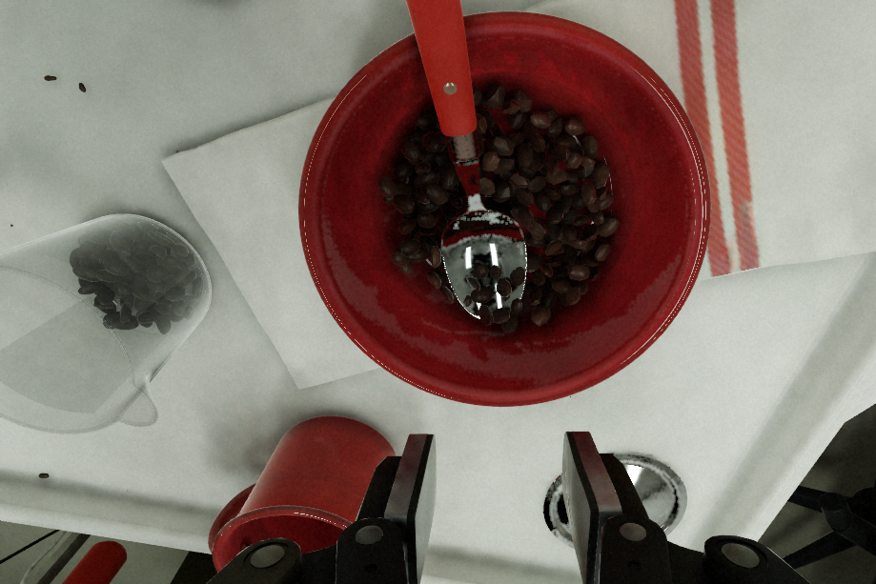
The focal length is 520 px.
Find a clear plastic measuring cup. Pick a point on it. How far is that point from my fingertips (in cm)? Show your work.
Where the fingertips would meet: at (498, 454), depth ≈ 14.7 cm
Clear plastic measuring cup: at (120, 328), depth ≈ 20.4 cm
Forward = object depth - fingertip depth = 20.4 - 14.7 = 5.7 cm
Right of the fingertips ≈ -14.8 cm
Down from the fingertips ≈ -3.3 cm
Distance = sqrt(forward^2 + right^2 + down^2) = sqrt(5.7^2 + (-14.8)^2 + (-3.3)^2) = 16.2 cm
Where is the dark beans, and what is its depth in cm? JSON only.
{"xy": [434, 182], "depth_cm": 23.9}
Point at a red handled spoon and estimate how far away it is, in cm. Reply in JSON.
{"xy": [433, 17], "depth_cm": 15.8}
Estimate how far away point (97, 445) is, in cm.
34.0
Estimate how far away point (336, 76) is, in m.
0.236
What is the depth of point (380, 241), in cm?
25.3
